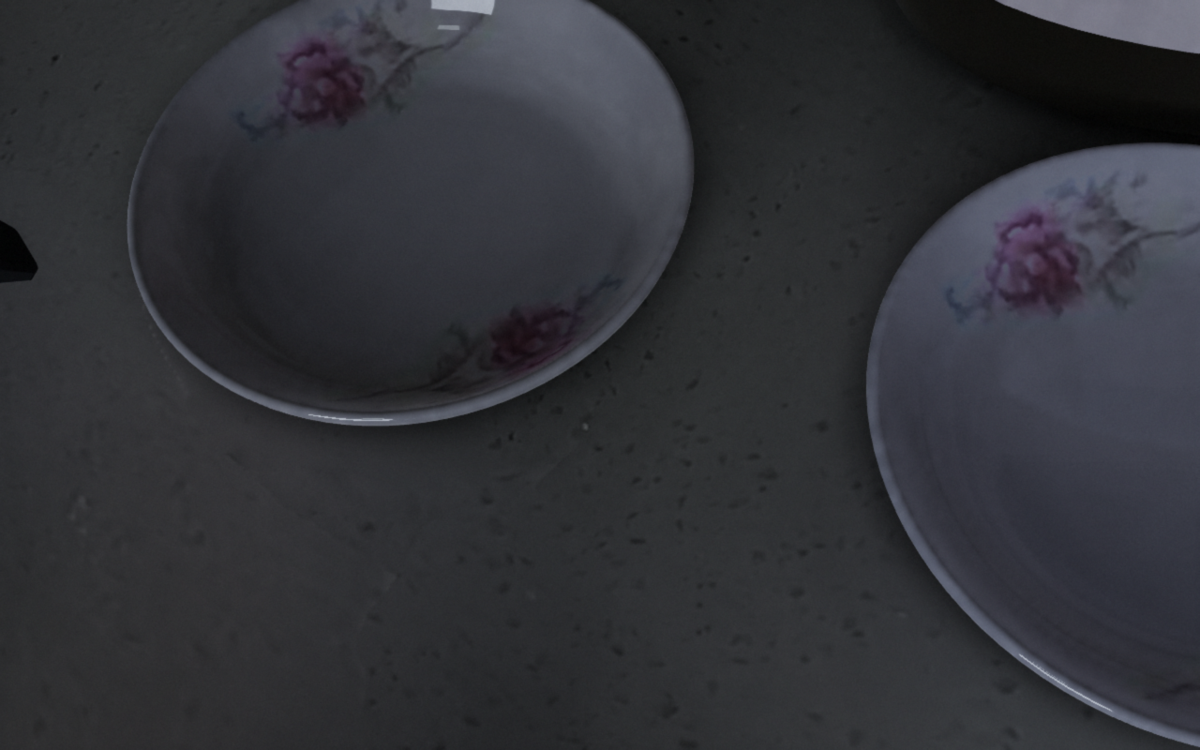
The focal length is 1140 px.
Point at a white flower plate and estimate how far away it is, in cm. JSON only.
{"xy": [372, 270], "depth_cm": 31.4}
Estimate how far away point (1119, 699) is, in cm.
22.7
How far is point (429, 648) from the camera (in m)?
0.27
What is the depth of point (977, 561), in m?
0.26
